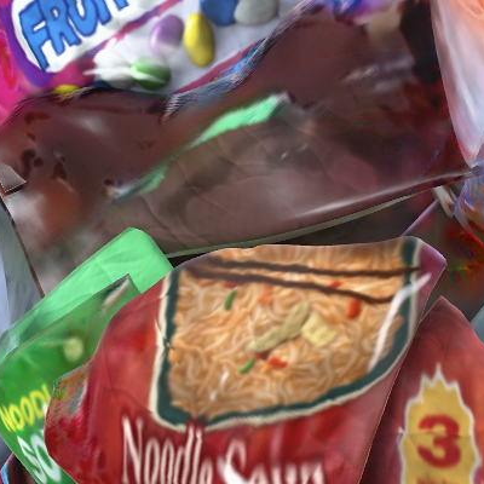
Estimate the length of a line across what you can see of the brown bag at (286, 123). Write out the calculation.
Actual size ≈ 24.2 cm
Edge pixels: (8, 219), (440, 71)
Apparent size = √((440 - 8)² + (219 - 71)²) = 457 px
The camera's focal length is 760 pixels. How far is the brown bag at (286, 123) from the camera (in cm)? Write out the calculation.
Distance from the camera = focal length × actual size / apparent size = 760 × 24.2 / 457 = 40.2 cm
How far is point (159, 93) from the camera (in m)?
0.406
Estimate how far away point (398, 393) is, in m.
0.275
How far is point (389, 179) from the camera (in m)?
0.359
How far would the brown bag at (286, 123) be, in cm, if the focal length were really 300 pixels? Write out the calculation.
Distance from the camera = focal length × actual size / apparent size = 300 × 24.2 / 457 = 15.9 cm
